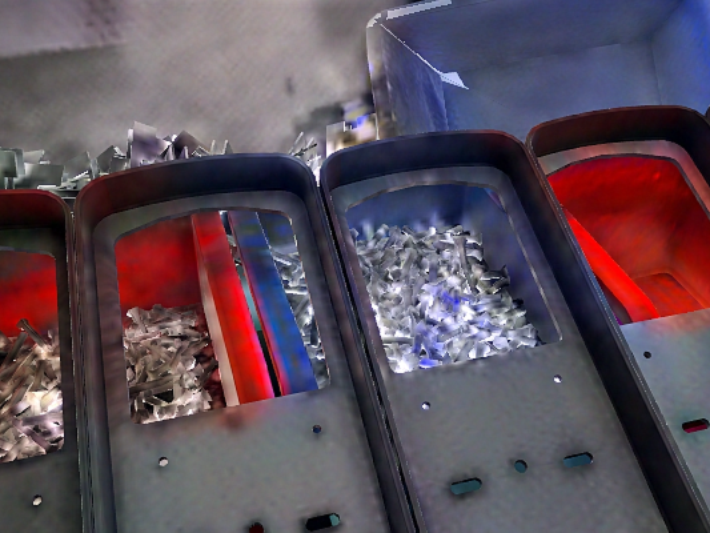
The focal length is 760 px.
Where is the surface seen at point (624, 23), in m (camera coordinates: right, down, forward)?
(0.151, -0.137, 0.425)

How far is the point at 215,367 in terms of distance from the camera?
12.46 inches

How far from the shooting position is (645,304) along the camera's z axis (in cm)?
27.7

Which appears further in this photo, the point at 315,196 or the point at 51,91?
the point at 51,91

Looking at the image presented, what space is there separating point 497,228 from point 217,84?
17.6 centimetres

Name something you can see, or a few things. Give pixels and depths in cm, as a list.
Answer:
- dark grey tray (195, 492): 20.1 cm

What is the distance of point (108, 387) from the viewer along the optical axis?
0.21 metres

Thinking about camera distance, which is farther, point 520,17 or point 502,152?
point 520,17

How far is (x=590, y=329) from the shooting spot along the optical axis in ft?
0.77

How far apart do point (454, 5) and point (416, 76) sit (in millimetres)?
44

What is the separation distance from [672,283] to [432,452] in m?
0.26

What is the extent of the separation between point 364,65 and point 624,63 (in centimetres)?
15.0

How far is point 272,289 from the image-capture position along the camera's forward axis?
28.7 cm

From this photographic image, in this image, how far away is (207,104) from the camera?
1.359 ft

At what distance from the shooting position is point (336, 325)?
0.759 ft

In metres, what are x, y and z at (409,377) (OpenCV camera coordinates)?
(0.016, 0.033, 0.227)

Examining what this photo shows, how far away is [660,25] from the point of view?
430mm

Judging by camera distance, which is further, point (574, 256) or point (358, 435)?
point (574, 256)
